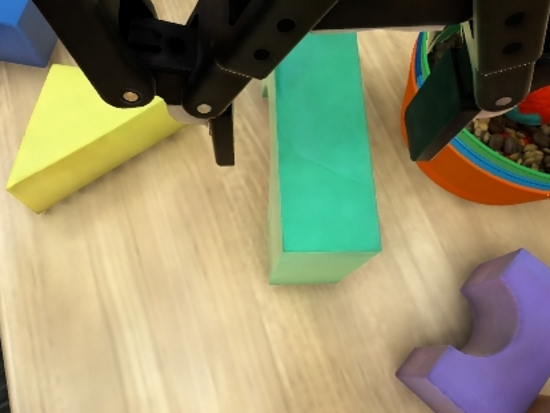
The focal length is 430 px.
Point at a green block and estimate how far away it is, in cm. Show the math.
Position in the image: (318, 125)
Edge pixels: (270, 160), (369, 156)
Size in pixels = sqrt((369 - 270)^2 + (160 - 156)^2) = 99 px
Physical size ≈ 4.3 cm
Depth = focal length * physical size / size in pixels = 430 * 4.3 / 99 = 18.7 cm
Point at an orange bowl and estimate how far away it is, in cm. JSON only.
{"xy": [469, 183], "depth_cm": 21.4}
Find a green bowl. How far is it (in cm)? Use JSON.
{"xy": [472, 140], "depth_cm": 18.4}
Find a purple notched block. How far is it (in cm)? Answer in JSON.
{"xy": [521, 319], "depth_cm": 18.5}
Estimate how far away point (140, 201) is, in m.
0.244
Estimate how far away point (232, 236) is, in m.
0.238
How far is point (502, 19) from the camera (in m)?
0.080
